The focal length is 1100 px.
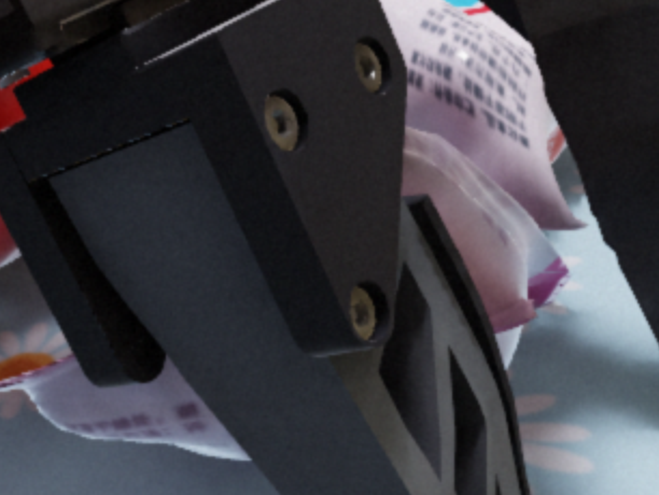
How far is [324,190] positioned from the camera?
0.10m

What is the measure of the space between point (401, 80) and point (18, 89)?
0.126 ft

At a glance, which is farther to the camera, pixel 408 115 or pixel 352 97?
pixel 408 115

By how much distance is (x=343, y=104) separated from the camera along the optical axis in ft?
0.34

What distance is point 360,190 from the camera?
4.10 inches

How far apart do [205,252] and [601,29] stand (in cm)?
10.7

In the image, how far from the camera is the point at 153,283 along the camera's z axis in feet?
0.38

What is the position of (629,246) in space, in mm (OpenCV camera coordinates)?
(52, 0, 202)

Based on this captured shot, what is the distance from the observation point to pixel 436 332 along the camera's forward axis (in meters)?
0.12

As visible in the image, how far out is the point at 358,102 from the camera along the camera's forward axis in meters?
0.11

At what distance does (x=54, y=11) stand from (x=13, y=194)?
0.093 ft

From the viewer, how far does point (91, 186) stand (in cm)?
11.2

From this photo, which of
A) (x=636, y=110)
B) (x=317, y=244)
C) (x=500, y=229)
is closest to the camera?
(x=317, y=244)

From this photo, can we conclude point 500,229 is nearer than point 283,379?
No

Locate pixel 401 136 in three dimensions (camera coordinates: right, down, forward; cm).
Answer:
(0.7, -1.1, 11.1)

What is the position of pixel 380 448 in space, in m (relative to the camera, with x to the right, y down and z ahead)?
(0.005, 0.020, 0.111)

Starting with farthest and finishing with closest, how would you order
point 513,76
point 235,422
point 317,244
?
point 513,76
point 235,422
point 317,244

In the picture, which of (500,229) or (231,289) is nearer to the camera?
(231,289)

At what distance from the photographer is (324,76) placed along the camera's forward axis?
0.10m

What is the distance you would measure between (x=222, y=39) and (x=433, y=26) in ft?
0.55

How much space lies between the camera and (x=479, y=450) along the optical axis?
12.7 cm

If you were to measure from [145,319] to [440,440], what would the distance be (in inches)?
1.34
